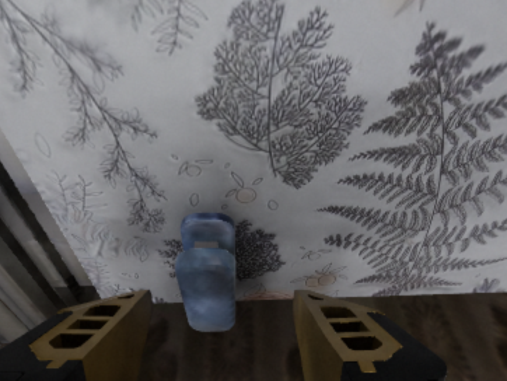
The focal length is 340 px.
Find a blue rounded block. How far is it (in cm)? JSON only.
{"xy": [205, 297], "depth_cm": 15.2}
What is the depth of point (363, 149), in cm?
13.3
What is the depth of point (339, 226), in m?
0.163
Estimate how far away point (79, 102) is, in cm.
11.9
